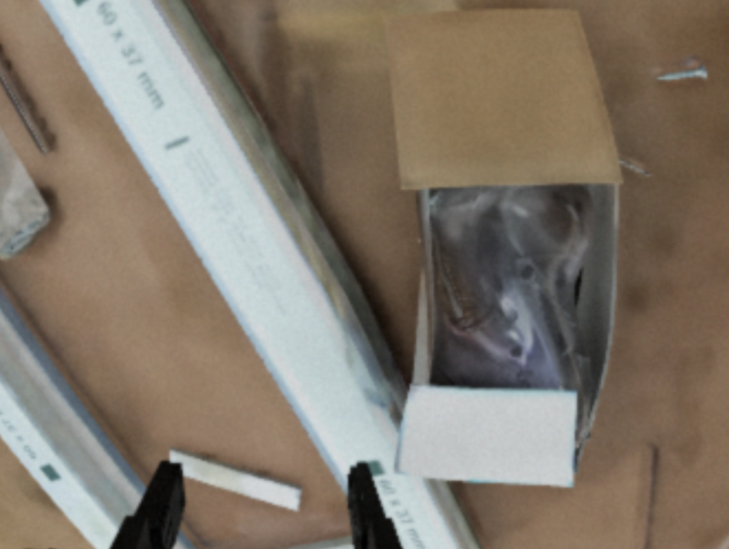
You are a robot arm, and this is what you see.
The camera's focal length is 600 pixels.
### Find the distance between the spot at (637, 234) and the camera. Measure in inches.
Depth: 10.6 inches.

### Compute the norm of the vector from the spot at (637, 234) to the spot at (384, 477). Measure in inches.
The distance is about 6.8 inches.

### please estimate depth for the spot at (34, 91)
Measure in inches.
The camera is 10.8 inches from the spot at (34, 91).

### how far is it the spot at (34, 91) to the spot at (602, 241)
Measure in inches.
The distance is about 11.1 inches.

